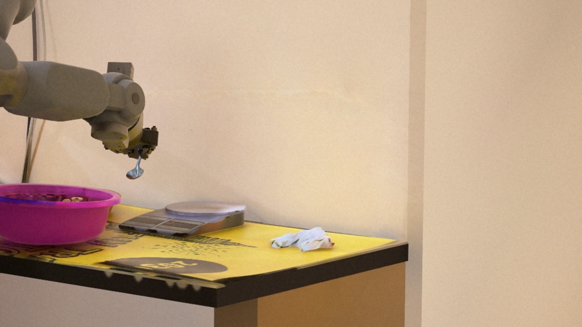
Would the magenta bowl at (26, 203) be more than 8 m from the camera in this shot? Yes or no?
no
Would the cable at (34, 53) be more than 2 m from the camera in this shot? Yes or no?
yes
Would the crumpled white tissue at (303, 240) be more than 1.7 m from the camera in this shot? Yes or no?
yes
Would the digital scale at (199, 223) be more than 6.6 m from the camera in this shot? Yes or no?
no
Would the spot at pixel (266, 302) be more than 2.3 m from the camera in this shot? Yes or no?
yes
